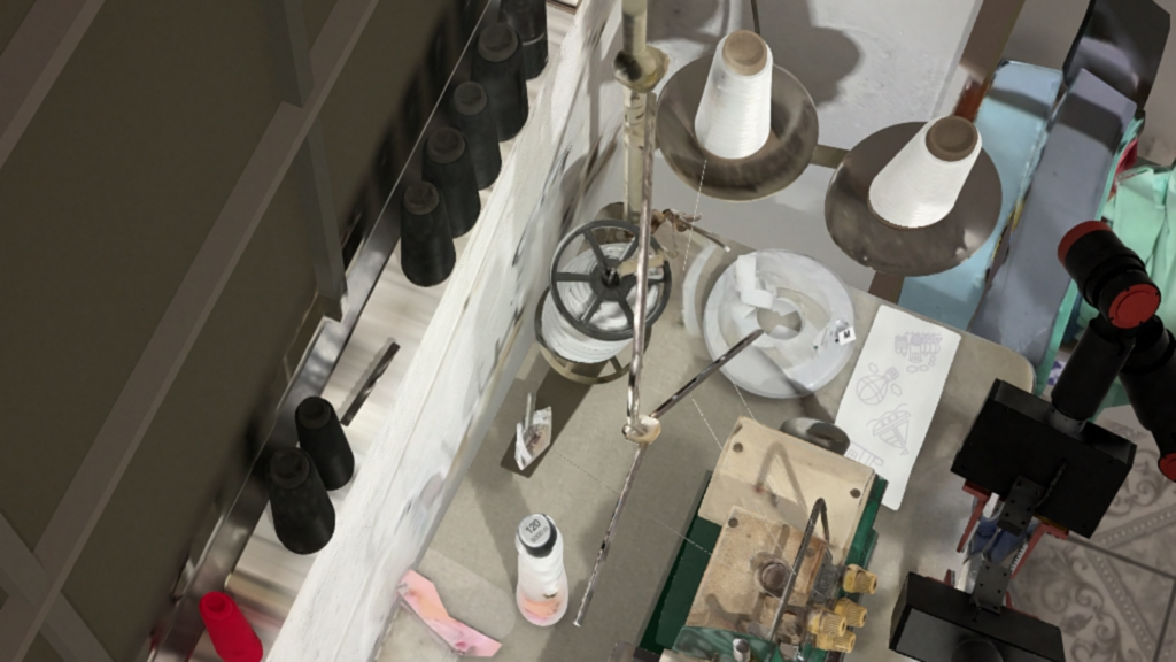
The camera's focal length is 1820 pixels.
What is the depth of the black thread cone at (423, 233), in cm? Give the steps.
Real span ~ 4.1 cm
Edge pixels: (400, 234), (451, 233)
Span in the image = sqrt((451 - 400)**2 + (234 - 233)**2) = 51 px
Distance = focal length * real span / span in the image = 1820 * 4.1 / 51 = 146.3 cm
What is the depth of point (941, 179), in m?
1.48
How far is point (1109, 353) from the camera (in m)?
1.58
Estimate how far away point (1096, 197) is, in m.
2.11
